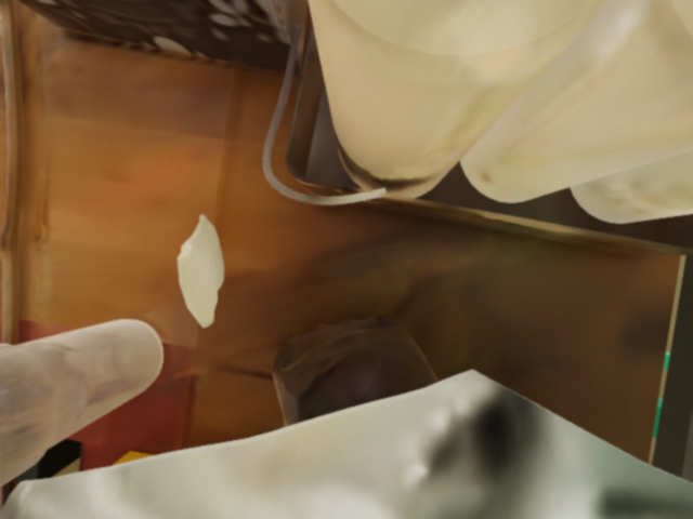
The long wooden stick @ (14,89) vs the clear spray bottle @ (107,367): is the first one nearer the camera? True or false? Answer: false
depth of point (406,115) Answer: 4.4 inches from the camera.
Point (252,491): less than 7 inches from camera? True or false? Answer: true
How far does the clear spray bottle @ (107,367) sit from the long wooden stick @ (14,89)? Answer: It comes to 10.9 inches.
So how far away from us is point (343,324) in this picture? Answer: 9.7 inches.
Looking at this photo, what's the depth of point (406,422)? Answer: Approximately 3.2 inches.
